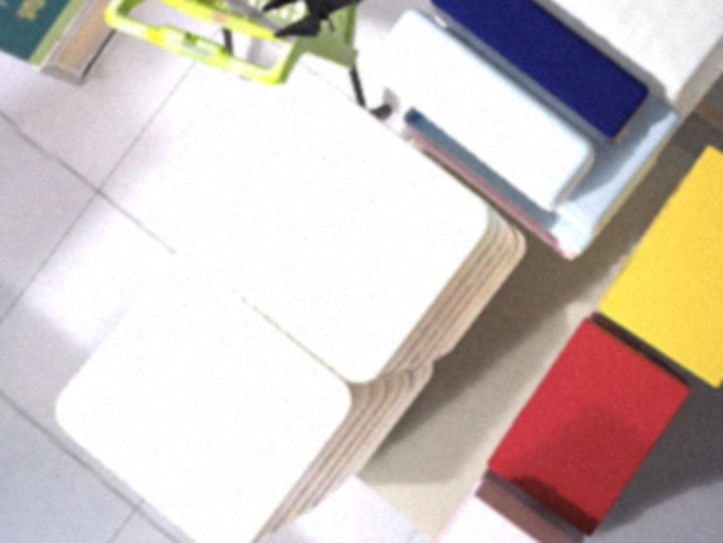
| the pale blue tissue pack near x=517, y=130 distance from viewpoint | 1.49 m |
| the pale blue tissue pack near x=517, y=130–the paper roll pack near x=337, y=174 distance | 0.31 m |
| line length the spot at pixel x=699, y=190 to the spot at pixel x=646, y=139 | 0.14 m |
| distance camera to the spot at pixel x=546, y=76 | 1.50 m |
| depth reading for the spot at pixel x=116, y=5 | 1.99 m |
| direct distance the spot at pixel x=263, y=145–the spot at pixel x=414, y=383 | 0.72 m |
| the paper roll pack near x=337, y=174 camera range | 1.64 m |
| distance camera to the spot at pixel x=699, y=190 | 1.51 m |
